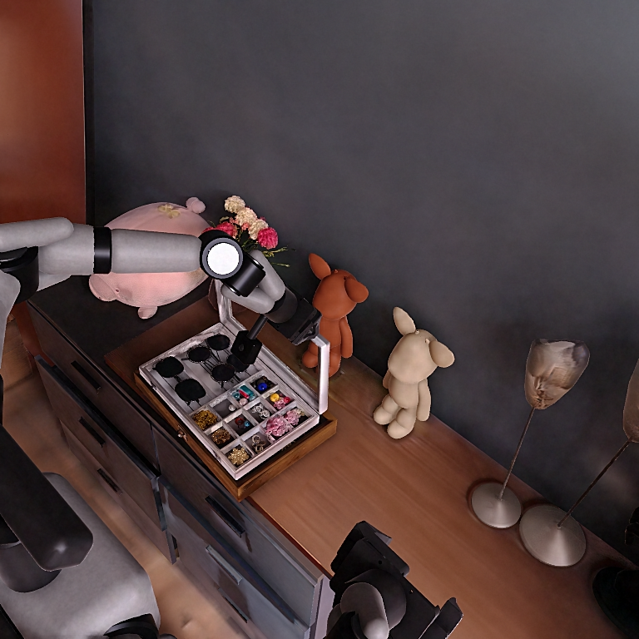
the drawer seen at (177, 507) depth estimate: 1.52 m
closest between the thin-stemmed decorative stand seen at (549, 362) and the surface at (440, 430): the thin-stemmed decorative stand seen at (549, 362)
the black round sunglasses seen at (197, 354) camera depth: 1.38 m
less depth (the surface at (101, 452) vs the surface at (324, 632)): the surface at (324, 632)
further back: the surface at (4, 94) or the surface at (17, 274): the surface at (4, 94)
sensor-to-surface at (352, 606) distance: 0.59 m
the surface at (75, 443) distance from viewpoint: 1.96 m
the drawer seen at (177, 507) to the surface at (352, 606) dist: 1.01 m
